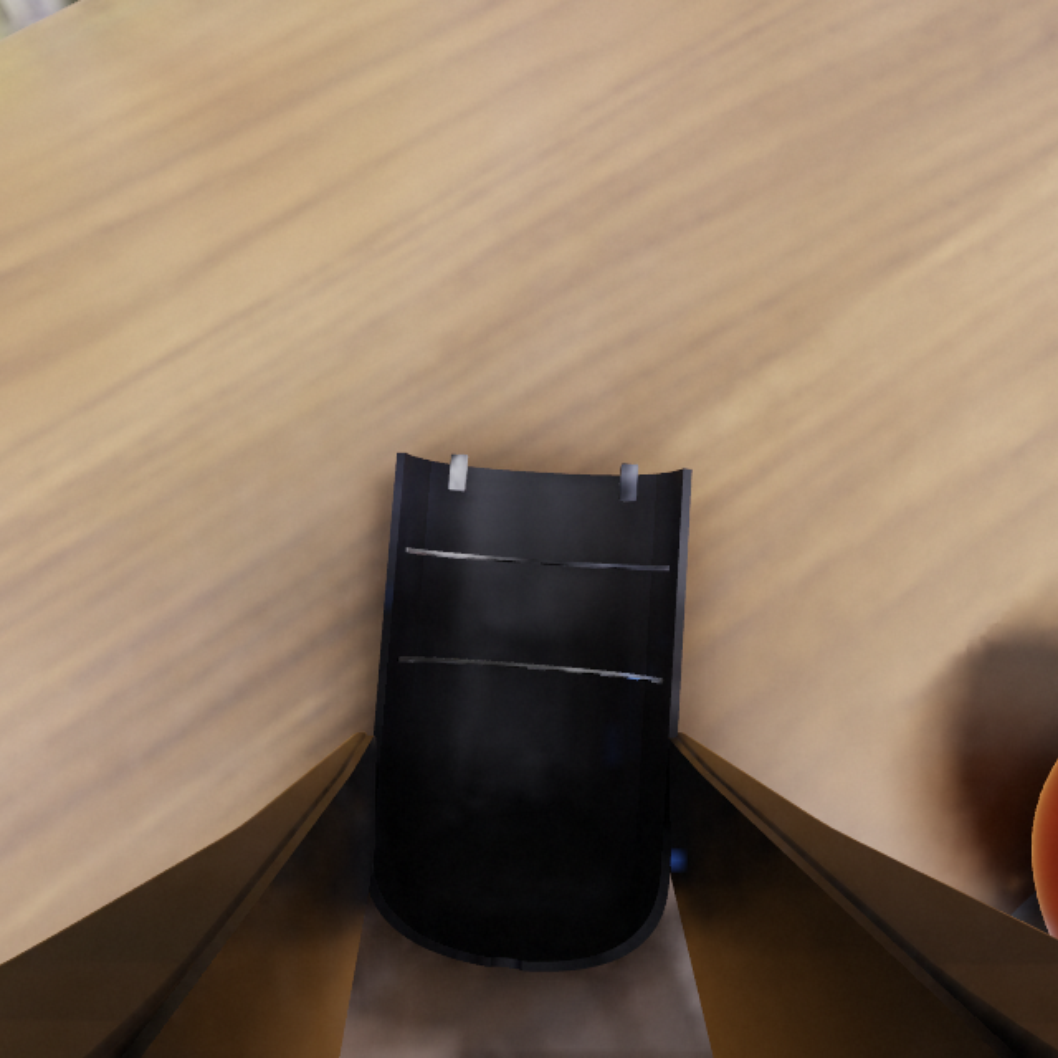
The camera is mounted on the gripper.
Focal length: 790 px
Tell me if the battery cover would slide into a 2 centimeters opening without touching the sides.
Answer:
No
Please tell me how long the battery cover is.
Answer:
Roughly 6.9 centimeters
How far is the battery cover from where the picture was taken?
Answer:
Roughly 11.9 centimeters
